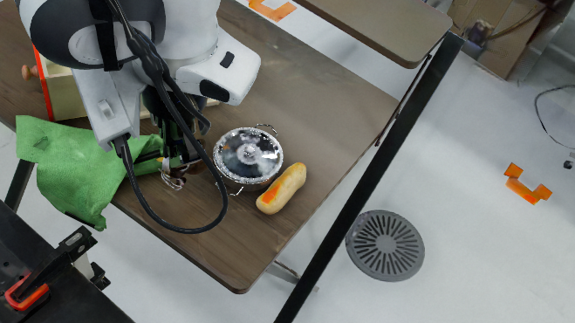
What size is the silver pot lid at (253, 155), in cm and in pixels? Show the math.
Actual size: about 9.8 cm
Endpoints: (214, 155), (283, 155)
Apparent size = 283 - 214 = 69 px
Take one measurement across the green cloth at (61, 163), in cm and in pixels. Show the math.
Actual size: about 15.7 cm
Endpoints: (16, 141), (115, 190)
Apparent size = sqrt((115 - 16)^2 + (190 - 141)^2) = 110 px
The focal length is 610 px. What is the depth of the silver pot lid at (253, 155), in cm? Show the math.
Depth = focal length * actual size / apparent size = 610 * 9.8 / 69 = 86.6 cm
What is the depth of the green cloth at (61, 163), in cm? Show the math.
Depth = focal length * actual size / apparent size = 610 * 15.7 / 110 = 87.1 cm
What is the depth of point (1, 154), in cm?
164.8
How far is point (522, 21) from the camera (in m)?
1.962
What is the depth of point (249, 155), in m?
0.869
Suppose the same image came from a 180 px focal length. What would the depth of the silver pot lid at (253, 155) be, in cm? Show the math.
Depth = focal length * actual size / apparent size = 180 * 9.8 / 69 = 25.6 cm
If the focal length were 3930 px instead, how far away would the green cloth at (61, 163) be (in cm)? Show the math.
Depth = focal length * actual size / apparent size = 3930 * 15.7 / 110 = 560.9 cm
